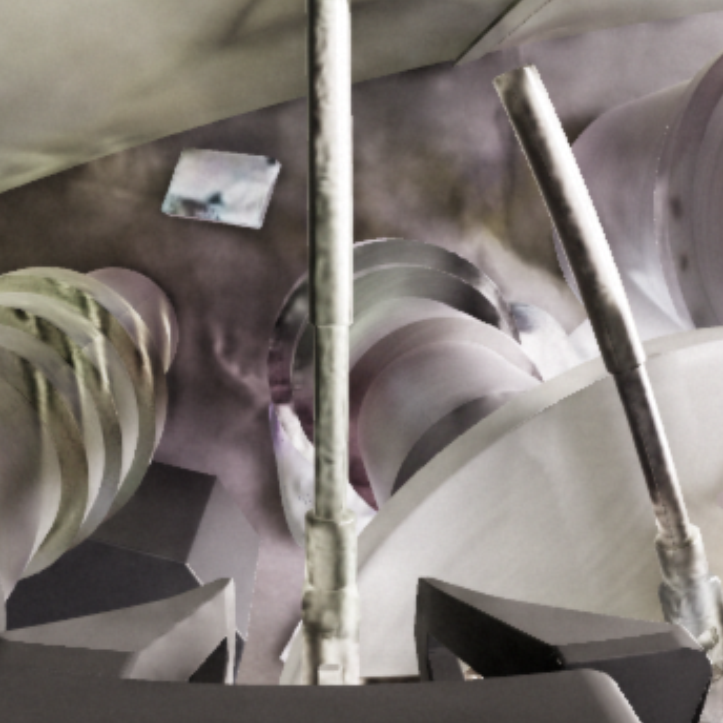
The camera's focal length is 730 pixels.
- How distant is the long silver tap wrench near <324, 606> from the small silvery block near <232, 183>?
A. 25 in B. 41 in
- A.
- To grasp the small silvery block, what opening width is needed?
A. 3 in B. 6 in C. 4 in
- C.
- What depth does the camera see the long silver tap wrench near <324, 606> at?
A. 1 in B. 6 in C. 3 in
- B.
